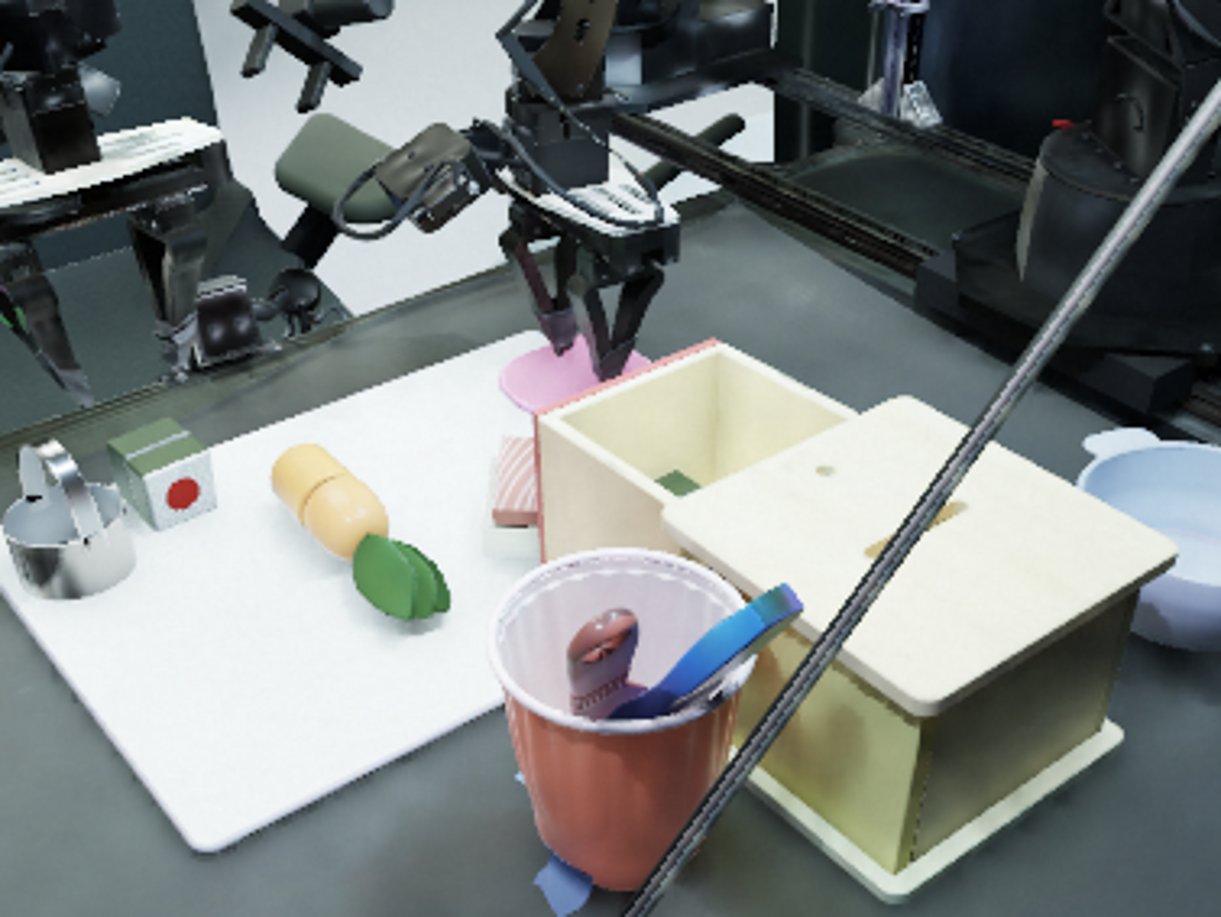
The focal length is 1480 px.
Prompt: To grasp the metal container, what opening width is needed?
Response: Something like 5.9 centimetres.

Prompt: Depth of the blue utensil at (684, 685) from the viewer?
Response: About 50.7 centimetres.

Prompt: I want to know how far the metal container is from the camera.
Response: The metal container sits about 75.2 centimetres away.

